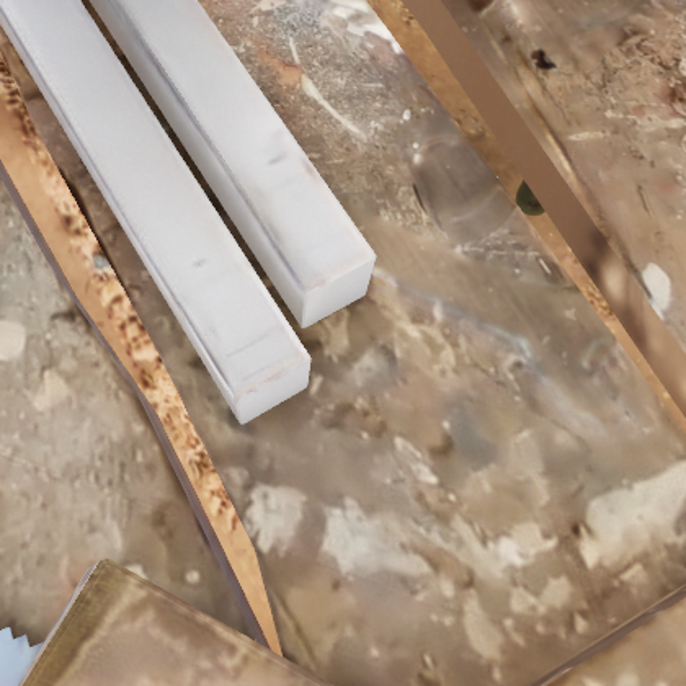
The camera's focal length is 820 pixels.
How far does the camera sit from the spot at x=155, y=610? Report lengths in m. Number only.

0.252

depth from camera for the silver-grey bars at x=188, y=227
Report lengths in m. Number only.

0.298

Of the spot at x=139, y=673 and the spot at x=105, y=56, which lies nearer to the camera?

spot at x=139, y=673

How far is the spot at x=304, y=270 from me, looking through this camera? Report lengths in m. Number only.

0.297

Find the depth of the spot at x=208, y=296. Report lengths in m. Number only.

0.291

